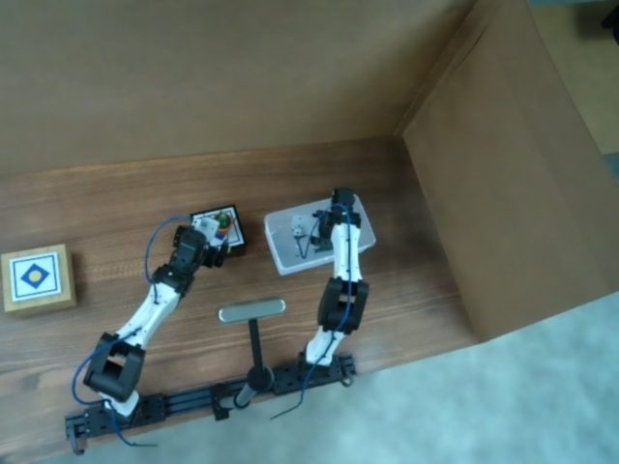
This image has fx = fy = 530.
Can you tell if the plinth located at x=242, y=248 is closer to the camera than pixel x=329, y=442?
Yep.
Let me know the depth of the tile located at x=44, y=275. Answer in feet. A rough figure will do.
5 ft.
How far apart, point to point, are the plinth located at x=242, y=248 and the tile located at x=44, y=275 in feet? A rough figure will do.
2 ft.
Is pixel x=485, y=399 or pixel x=279, y=63 the nearer one?
Pixel x=279, y=63.
Give me the direct distance from pixel x=456, y=445 to the block located at x=15, y=311. Answer in feet. A rough figure will do.
6 ft.
How much farther off is pixel x=368, y=359 than pixel x=565, y=245 in feet? A rough figure will do.
1 ft.
The block located at x=15, y=311 — depth in feet? A rough figure will do.
5 ft.
What distance separates pixel x=456, y=445 from the camera in feet? A rough figure will do.
8 ft.
